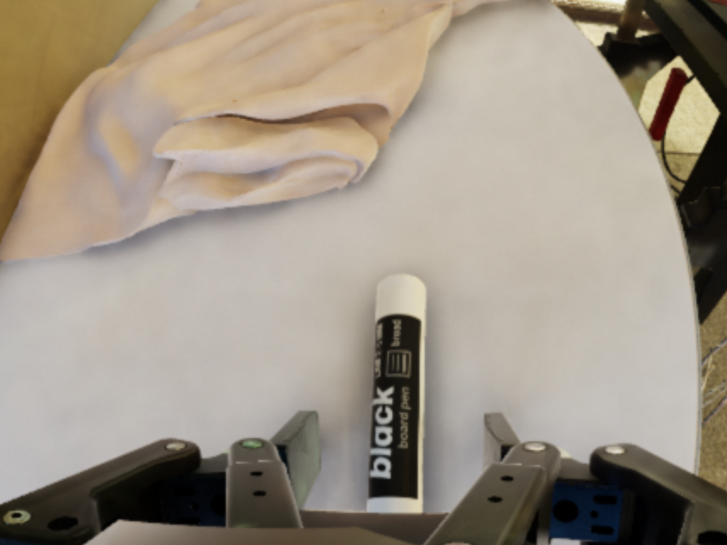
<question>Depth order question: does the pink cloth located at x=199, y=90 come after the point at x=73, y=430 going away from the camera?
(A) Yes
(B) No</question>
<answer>(A) Yes</answer>
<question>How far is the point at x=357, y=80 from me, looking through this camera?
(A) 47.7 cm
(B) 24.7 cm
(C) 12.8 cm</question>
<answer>(B) 24.7 cm</answer>
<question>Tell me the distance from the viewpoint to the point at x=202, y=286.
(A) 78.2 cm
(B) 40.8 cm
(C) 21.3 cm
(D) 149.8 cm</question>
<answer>(C) 21.3 cm</answer>
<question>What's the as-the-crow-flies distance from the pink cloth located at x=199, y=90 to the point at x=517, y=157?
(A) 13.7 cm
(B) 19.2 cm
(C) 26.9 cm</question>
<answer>(B) 19.2 cm</answer>
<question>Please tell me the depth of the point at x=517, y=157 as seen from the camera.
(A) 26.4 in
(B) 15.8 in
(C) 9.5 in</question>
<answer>(C) 9.5 in</answer>
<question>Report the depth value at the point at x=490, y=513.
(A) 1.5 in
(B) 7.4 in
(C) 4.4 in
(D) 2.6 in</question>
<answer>(D) 2.6 in</answer>
